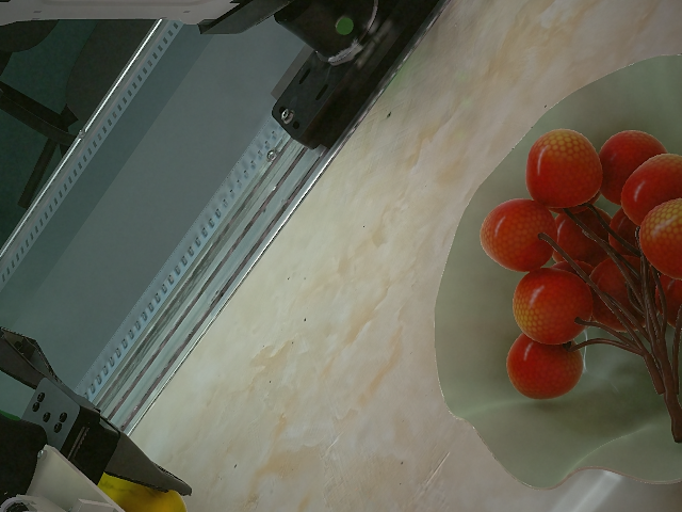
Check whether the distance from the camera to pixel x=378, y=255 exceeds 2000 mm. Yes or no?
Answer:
no
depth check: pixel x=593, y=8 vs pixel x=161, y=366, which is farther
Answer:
pixel x=161, y=366
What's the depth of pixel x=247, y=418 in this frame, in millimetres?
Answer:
768 mm
